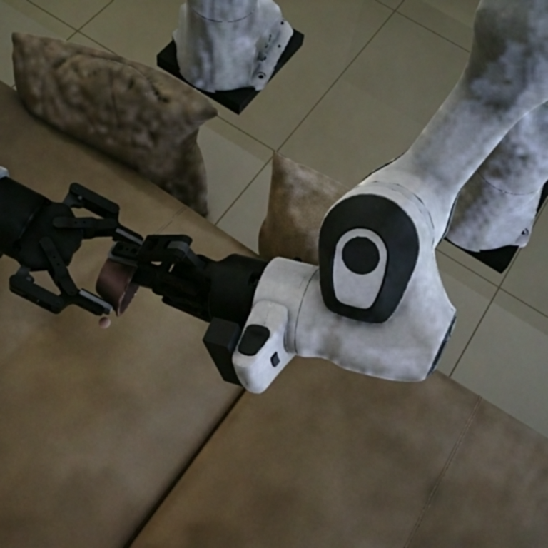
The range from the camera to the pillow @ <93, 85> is 1095mm.
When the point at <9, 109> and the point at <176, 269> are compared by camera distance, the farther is the point at <9, 109>.
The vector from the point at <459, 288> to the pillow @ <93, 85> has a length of 897mm.
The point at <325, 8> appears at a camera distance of 1894mm.
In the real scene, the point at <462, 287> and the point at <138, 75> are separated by 863mm, point to point.
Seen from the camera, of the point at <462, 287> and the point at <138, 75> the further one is the point at <462, 287>.
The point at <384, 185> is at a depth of 609mm.
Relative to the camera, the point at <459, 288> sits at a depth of 1554mm.
